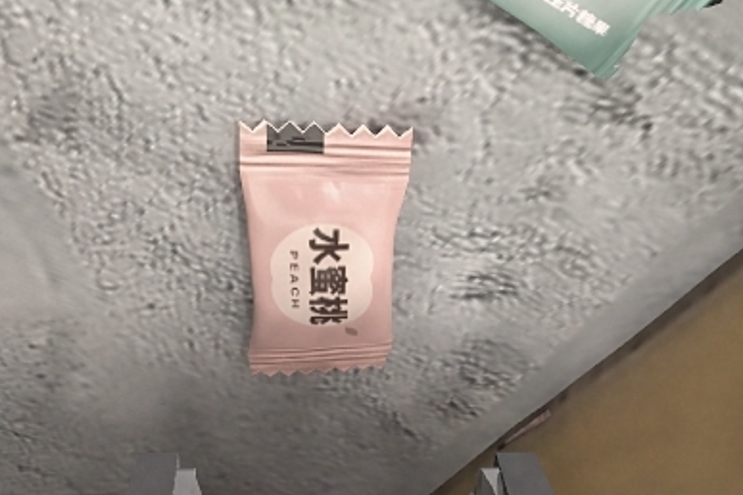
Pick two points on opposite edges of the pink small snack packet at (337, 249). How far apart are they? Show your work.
Actual size ~ 2.0 cm
Edges: (247, 249), (393, 249)
Size in pixels = 393 - 247 = 146 px
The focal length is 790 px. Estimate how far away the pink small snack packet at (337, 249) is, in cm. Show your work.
Depth = focal length * actual size / size in pixels = 790 * 2.0 / 146 = 10.8 cm
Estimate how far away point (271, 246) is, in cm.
11.0
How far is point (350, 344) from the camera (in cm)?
12.6
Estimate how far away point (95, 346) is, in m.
0.13
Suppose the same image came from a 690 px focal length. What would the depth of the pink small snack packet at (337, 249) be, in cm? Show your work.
Depth = focal length * actual size / size in pixels = 690 * 2.0 / 146 = 9.5 cm
